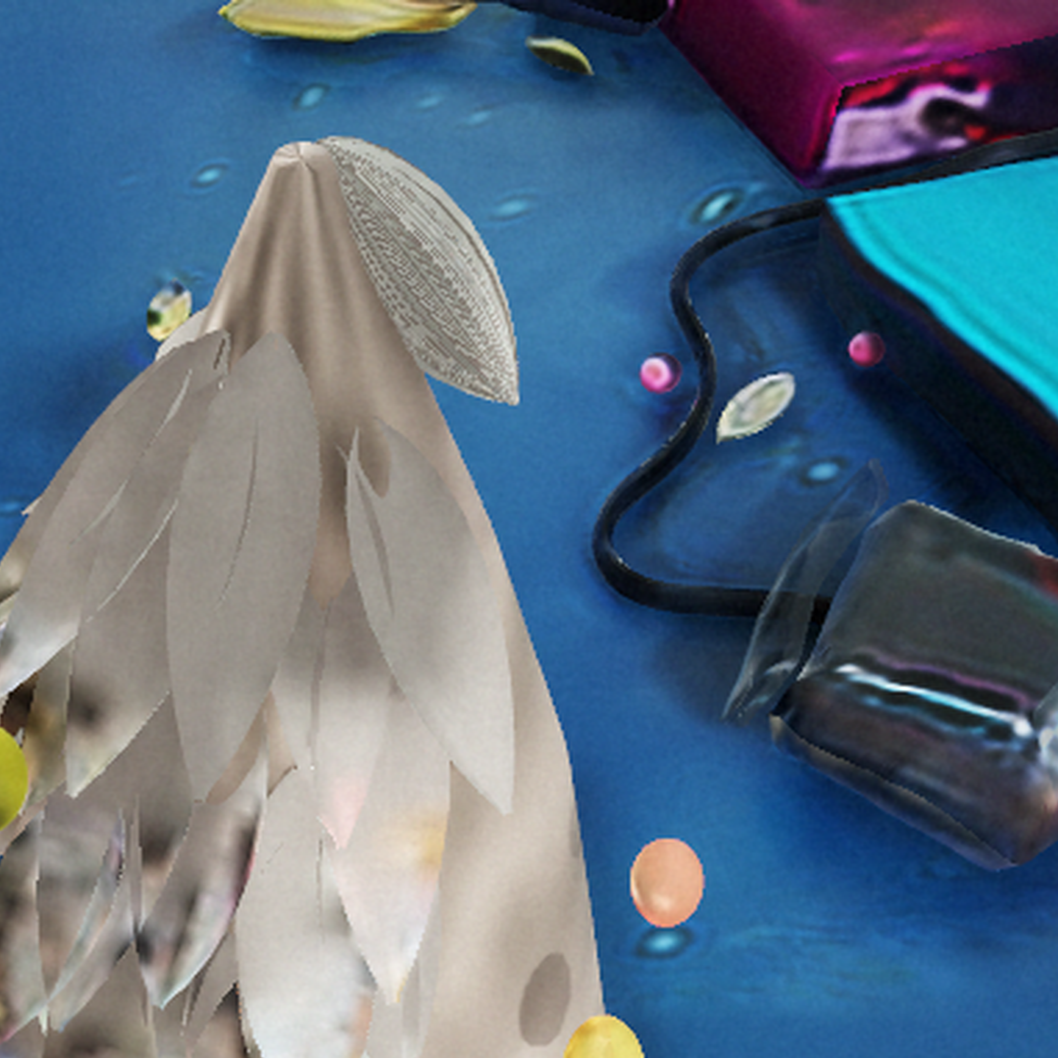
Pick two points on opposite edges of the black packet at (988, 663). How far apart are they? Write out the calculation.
True size ≈ 4.9 cm
Endpoints: (903, 821), (1048, 555)
Apparent size = √((1048 − 903)² + (821 − 555)²) = 303 px
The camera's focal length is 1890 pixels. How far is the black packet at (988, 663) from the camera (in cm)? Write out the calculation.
Depth = focal length × true size / apparent size = 1890 × 4.9 / 303 = 30.6 cm
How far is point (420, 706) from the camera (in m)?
0.10
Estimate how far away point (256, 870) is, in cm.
11.1
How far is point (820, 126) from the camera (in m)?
0.41
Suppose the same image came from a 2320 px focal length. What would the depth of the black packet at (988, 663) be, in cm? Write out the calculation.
Depth = focal length × true size / apparent size = 2320 × 4.9 / 303 = 37.5 cm
